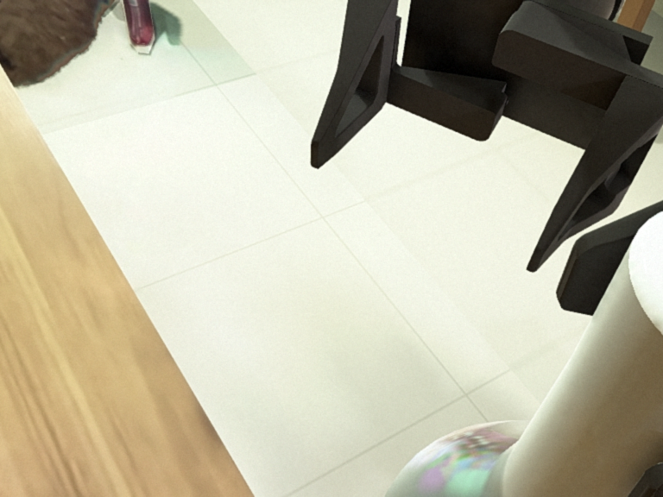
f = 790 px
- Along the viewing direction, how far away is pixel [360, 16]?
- 31.2cm
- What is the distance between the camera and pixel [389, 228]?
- 183.9cm
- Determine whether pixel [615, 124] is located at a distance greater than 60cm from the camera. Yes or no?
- no
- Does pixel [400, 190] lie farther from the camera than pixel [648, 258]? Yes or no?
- yes
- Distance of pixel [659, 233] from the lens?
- 9.7cm
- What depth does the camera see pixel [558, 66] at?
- 30.8cm
